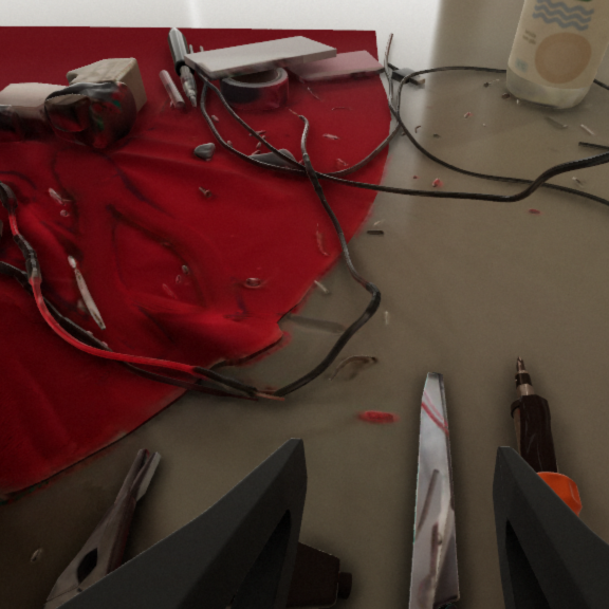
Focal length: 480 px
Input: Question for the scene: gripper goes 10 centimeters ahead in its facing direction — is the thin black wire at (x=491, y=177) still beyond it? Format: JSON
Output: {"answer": true}
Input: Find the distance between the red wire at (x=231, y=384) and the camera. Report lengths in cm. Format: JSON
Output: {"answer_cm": 22.2}
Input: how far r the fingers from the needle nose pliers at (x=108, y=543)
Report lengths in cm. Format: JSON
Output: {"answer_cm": 13.1}
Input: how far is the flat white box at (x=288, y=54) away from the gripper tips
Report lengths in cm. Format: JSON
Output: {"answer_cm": 43.7}
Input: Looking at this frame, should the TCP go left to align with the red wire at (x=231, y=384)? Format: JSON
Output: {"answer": true}
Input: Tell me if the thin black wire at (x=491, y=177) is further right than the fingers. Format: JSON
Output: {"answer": true}
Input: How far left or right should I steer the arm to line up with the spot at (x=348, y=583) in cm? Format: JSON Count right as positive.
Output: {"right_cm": -1.8}
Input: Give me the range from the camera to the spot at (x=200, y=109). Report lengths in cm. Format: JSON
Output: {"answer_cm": 41.5}
